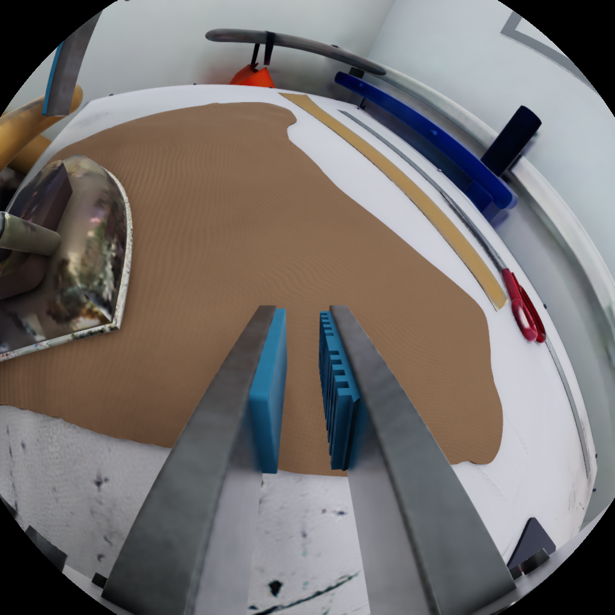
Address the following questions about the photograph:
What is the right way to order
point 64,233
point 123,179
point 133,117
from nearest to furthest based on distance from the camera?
point 64,233, point 123,179, point 133,117

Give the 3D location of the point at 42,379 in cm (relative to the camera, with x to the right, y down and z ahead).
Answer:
(-14.7, 4.0, 7.7)

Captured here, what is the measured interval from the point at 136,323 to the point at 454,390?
0.214m

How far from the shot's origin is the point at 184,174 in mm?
186

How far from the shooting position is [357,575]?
8.0 centimetres

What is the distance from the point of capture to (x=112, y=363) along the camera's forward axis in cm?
9.9

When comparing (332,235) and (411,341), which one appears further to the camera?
(332,235)

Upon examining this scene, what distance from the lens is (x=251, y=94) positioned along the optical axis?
1.354ft

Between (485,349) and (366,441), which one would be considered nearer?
(366,441)

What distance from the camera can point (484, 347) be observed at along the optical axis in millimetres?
193

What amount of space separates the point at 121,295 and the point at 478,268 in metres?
0.366

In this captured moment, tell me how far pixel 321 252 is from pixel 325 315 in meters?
0.110

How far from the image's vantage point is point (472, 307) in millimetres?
216

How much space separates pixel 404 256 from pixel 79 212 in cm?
25.3

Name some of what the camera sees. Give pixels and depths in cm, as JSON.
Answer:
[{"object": "long metal ruler", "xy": [552, 353], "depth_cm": 25.0}, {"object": "red handled scissors", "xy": [531, 319], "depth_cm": 24.1}, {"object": "long tan strip", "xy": [410, 187], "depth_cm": 32.6}, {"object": "iron", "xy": [44, 232], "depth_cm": 6.8}]

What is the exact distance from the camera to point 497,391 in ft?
0.580

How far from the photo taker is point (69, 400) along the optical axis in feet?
0.266

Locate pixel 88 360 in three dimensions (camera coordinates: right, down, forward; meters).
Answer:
(-0.116, 0.028, 0.094)
